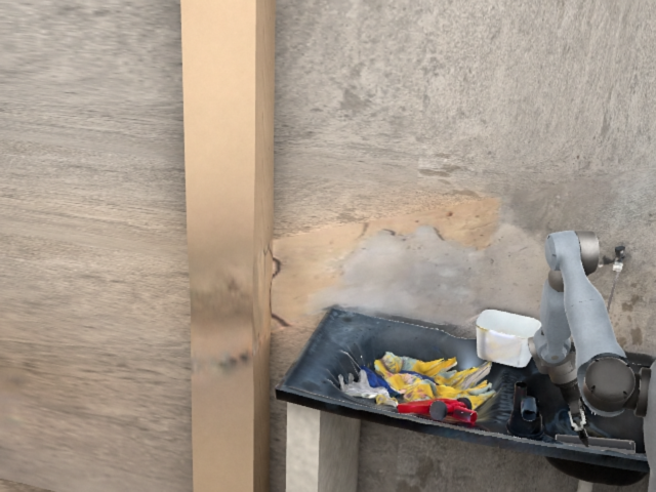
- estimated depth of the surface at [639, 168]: 247 centimeters
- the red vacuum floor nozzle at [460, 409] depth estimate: 239 centimeters
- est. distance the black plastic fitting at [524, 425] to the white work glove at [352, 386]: 51 centimeters
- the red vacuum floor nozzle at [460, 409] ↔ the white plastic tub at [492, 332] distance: 32 centimeters
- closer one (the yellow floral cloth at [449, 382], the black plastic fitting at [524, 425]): the black plastic fitting
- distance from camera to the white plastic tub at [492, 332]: 262 centimeters
